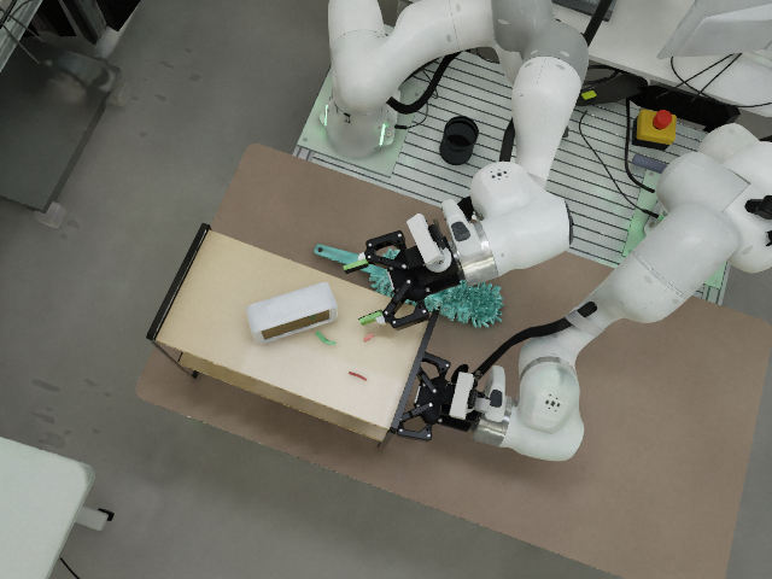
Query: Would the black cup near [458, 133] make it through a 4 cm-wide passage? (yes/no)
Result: No.
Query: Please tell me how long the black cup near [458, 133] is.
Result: 11.9 cm.
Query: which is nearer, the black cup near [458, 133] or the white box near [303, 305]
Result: The white box.
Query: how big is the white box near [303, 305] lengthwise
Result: 13.2 cm.
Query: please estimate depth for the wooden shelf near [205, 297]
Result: 116.1 cm.
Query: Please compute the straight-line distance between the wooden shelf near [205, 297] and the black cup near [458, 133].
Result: 87.6 cm.
